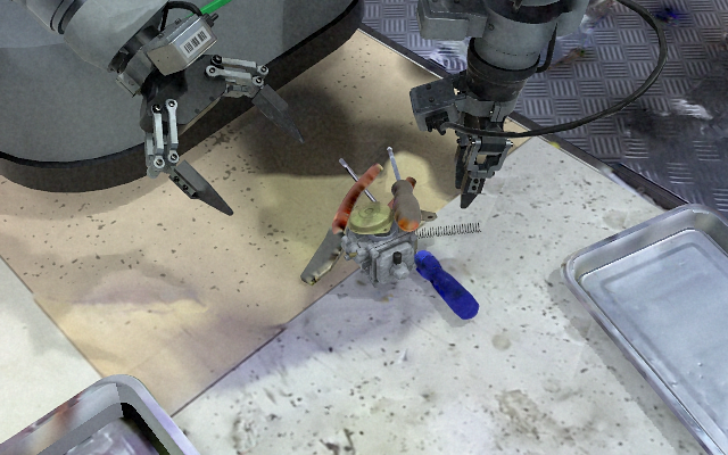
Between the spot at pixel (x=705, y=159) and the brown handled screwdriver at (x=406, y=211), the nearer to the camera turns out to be the brown handled screwdriver at (x=406, y=211).
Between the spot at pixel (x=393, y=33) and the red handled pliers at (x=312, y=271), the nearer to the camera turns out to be the red handled pliers at (x=312, y=271).
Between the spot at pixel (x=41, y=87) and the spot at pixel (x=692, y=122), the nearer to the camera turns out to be the spot at pixel (x=41, y=87).
